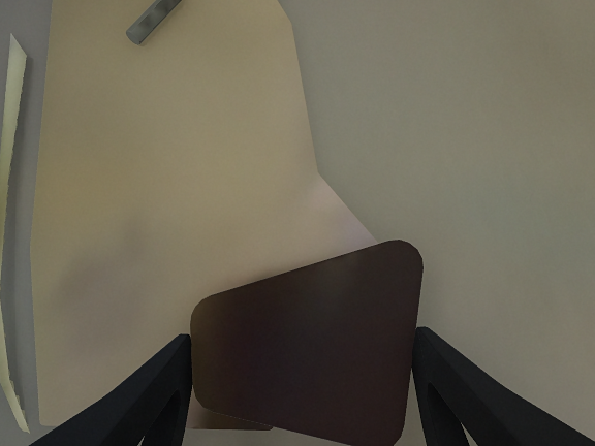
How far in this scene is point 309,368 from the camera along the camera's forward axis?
0.115 meters

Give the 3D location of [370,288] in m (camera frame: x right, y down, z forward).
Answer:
(0.022, 0.020, 0.123)

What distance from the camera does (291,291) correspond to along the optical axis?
123mm

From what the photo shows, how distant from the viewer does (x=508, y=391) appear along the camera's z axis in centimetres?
7.8

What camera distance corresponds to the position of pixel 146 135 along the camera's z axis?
18.0 centimetres

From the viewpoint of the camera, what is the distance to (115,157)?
176 mm

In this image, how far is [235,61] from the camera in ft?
0.637

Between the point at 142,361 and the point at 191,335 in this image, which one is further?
the point at 142,361

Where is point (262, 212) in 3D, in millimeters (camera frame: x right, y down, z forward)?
(-14, -4, 166)

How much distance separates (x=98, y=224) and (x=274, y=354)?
0.312ft

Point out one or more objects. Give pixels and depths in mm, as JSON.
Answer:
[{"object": "dark brown block", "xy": [300, 327], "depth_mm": 119}, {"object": "grey rod", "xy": [143, 31], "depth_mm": 194}]

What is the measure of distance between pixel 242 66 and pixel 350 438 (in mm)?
161

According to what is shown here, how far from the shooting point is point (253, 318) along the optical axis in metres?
0.120

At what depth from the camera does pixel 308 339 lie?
118 mm

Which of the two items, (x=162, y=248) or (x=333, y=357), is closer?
(x=333, y=357)

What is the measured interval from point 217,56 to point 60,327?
0.444ft

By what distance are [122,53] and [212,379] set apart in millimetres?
162

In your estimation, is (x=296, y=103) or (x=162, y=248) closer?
(x=162, y=248)
